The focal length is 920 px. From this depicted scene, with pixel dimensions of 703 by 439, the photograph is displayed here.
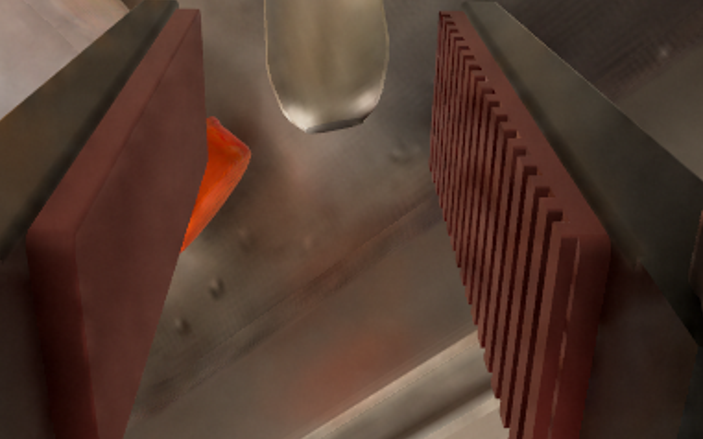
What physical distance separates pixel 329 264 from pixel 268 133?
0.045 metres

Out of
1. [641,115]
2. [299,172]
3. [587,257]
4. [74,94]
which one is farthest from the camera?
[299,172]

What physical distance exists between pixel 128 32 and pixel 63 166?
0.040 metres

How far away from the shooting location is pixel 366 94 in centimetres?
11.7

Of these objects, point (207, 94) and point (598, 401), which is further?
point (207, 94)

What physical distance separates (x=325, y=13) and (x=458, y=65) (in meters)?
0.027

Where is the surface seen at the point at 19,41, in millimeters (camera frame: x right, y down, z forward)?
(-85, -45, 234)

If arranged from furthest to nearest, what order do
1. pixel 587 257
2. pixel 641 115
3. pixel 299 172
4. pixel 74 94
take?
1. pixel 299 172
2. pixel 641 115
3. pixel 74 94
4. pixel 587 257

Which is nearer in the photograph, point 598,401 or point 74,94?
point 598,401

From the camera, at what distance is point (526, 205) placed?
0.068 meters

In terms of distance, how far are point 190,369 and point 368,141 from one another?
9.6 centimetres

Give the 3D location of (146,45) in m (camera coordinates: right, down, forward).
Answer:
(-0.022, -0.019, 0.099)

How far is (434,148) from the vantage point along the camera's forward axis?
12.3cm

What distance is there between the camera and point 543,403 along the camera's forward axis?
0.209 feet

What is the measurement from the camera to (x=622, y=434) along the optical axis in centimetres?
5.5

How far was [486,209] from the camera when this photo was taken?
0.277 ft

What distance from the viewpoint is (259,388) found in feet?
0.777

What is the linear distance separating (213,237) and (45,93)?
8.72 inches

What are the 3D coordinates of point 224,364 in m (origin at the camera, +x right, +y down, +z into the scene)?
(-0.041, 0.046, 0.291)

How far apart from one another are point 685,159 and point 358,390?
0.075 metres

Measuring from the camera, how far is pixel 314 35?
122 mm

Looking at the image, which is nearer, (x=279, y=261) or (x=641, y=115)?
(x=641, y=115)

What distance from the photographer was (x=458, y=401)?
6.57 inches
